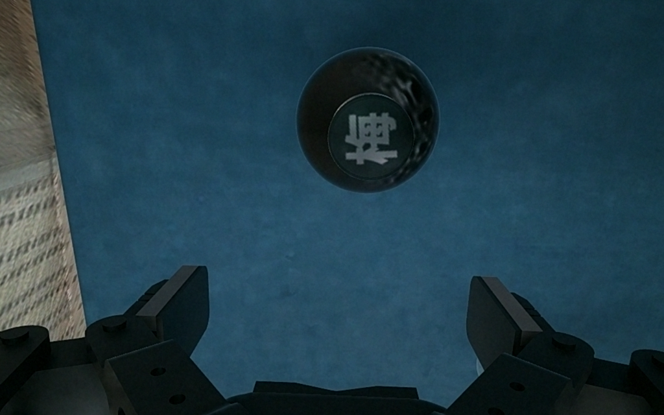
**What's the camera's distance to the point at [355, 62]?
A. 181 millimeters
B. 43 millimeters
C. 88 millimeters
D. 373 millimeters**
A

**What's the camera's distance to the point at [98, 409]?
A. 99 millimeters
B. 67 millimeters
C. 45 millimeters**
A

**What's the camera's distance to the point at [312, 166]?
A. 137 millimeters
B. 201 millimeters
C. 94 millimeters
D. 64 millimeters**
B

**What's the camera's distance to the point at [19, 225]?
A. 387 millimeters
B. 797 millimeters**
A

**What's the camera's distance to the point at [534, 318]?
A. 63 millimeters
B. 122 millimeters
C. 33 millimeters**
B

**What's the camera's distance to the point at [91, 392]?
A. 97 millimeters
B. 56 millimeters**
A

